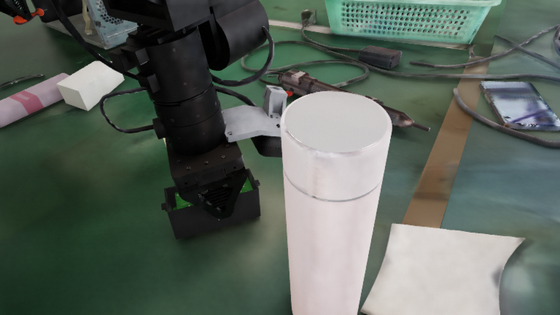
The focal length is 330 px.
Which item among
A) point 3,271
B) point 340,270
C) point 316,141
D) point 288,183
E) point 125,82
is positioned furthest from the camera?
point 125,82

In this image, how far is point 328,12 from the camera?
0.830 meters

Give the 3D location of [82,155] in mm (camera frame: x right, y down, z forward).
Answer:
(-311, -3, 523)

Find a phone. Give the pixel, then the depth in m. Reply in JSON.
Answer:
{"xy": [504, 99], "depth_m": 0.557}

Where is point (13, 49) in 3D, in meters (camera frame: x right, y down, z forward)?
(-0.729, -0.294, 0.912)

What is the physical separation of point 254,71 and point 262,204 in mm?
379

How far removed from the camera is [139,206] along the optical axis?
0.431 meters

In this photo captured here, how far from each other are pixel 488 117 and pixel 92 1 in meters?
0.881

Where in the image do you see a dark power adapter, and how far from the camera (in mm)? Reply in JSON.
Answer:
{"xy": [375, 55], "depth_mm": 692}

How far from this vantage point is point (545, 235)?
0.363 metres

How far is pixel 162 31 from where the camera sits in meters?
0.255

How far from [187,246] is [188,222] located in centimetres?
3.3

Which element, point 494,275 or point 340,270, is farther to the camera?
point 494,275

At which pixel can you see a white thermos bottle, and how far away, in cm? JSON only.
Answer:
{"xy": [343, 229], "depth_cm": 19.6}

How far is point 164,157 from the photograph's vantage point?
0.507 metres

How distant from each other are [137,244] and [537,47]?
876mm

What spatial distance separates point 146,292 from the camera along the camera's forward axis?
339 mm

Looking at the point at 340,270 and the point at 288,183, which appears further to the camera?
the point at 340,270

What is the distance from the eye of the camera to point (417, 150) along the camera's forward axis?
0.485m

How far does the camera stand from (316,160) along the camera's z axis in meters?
0.167
